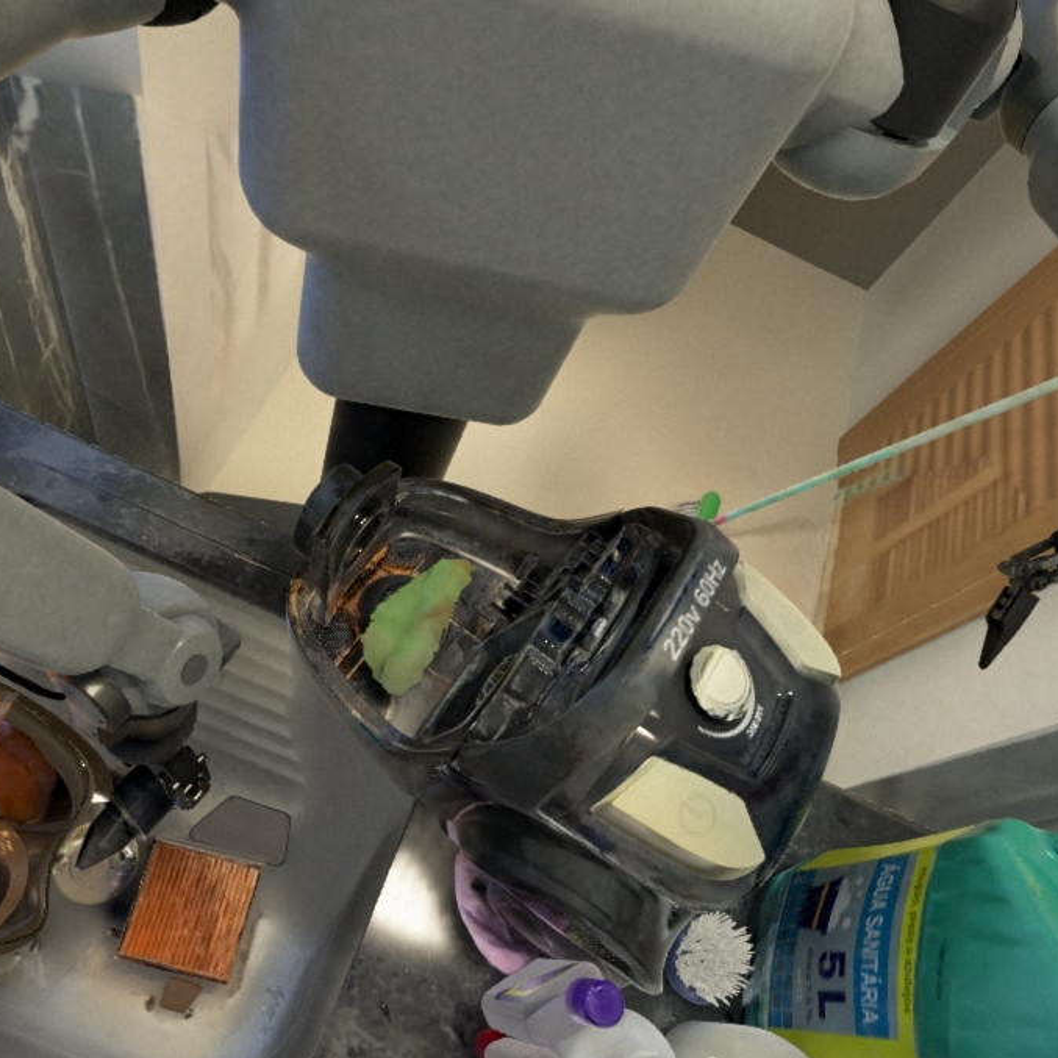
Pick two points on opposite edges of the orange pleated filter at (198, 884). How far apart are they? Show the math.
Physical size ≈ 10.6 cm
Endpoints: (148, 861), (251, 910)
Apparent size = √((251 - 148)² + (910 - 861)²) = 114 px
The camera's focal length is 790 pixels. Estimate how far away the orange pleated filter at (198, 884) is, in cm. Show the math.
Distance = focal length × physical size / apparent size = 790 × 10.6 / 114 = 73.5 cm
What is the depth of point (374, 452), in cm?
74.4
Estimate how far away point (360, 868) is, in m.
0.78
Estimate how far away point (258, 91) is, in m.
0.42
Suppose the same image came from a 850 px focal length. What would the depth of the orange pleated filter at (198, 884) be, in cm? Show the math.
Distance = focal length × physical size / apparent size = 850 × 10.6 / 114 = 79.0 cm
